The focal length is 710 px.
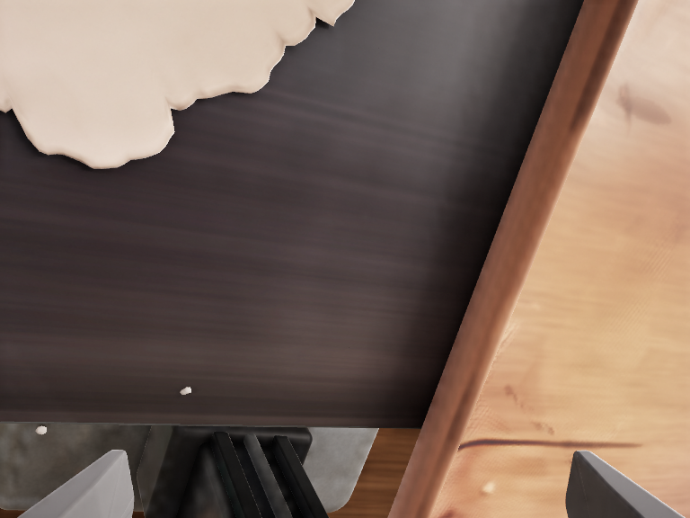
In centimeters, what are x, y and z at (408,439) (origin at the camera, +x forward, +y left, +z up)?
(122.6, -11.0, -31.3)

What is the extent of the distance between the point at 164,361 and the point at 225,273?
0.030 meters

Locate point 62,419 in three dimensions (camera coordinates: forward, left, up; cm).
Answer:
(19.4, 7.8, -4.4)

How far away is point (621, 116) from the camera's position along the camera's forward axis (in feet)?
0.657

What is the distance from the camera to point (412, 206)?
0.691ft

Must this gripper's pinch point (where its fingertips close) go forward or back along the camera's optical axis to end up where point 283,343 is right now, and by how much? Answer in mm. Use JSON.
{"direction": "forward", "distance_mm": 71}

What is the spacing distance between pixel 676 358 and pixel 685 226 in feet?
0.177

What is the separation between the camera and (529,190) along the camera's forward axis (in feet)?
0.695

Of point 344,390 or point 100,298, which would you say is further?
point 344,390

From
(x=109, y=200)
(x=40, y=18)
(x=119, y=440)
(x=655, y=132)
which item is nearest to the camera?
(x=40, y=18)

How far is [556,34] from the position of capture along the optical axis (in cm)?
20.6

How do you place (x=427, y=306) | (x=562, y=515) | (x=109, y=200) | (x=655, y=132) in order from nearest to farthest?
(x=109, y=200) < (x=655, y=132) < (x=427, y=306) < (x=562, y=515)

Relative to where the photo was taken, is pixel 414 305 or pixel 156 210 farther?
pixel 414 305

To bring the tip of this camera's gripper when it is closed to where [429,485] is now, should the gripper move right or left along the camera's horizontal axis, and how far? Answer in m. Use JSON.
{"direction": "right", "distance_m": 0.027}

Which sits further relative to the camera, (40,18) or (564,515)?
(564,515)

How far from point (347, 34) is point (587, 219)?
90 millimetres

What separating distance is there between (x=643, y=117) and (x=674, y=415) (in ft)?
0.409

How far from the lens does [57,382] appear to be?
18.9 cm

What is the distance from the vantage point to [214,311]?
19.9 centimetres

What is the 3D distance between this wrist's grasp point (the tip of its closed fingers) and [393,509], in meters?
0.123

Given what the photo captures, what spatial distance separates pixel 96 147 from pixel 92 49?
2.3 centimetres

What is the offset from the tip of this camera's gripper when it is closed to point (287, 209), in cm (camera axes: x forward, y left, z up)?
(5.4, 1.7, 5.7)

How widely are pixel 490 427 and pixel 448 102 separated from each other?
0.105 metres

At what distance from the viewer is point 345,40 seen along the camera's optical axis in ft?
0.599

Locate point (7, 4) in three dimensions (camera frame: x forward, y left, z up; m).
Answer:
(0.149, 0.071, 0.054)

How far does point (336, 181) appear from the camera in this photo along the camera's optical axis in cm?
19.8

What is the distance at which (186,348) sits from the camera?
0.200 metres
